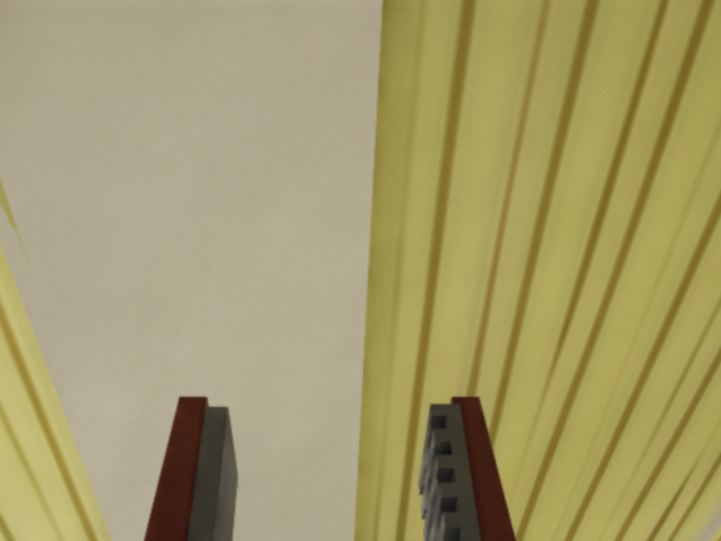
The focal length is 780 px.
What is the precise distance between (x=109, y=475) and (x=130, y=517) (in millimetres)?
27

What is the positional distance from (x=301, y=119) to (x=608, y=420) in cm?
18.0

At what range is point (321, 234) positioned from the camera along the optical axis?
19.7cm

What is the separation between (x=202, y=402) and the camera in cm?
10.5

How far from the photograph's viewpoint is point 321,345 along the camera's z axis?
0.739 ft

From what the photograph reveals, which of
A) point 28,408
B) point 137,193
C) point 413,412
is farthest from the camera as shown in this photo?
point 413,412

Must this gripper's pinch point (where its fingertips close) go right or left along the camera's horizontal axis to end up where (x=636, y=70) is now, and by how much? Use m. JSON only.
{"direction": "right", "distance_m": 0.070}

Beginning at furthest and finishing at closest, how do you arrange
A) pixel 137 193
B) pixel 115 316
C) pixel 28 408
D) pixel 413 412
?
pixel 413 412, pixel 28 408, pixel 115 316, pixel 137 193

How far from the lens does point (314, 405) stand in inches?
9.60

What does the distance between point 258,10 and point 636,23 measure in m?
0.086

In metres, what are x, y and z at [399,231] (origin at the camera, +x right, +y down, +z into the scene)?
(0.010, -0.010, 0.206)

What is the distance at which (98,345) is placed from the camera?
0.211 metres

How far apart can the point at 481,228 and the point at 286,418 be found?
0.088m

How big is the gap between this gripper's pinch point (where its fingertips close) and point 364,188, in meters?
0.089

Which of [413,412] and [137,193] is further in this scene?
[413,412]

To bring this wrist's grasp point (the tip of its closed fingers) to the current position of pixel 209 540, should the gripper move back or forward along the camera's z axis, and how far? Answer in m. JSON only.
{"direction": "back", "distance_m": 0.021}

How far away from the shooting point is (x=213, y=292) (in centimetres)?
20.4

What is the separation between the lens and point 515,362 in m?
0.255

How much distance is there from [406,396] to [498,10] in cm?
13.1

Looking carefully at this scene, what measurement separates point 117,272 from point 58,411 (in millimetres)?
63

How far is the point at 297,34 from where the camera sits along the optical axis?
0.524 ft

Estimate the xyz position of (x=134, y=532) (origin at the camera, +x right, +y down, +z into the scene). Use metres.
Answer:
(-0.082, 0.095, 0.278)

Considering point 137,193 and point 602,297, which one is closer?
point 137,193

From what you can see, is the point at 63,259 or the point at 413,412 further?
the point at 413,412

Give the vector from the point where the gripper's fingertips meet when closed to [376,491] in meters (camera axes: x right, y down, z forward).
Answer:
(0.010, 0.058, 0.179)

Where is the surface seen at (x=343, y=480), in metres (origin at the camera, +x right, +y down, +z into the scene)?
(-0.006, 0.074, 0.275)

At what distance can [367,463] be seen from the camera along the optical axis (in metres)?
0.278
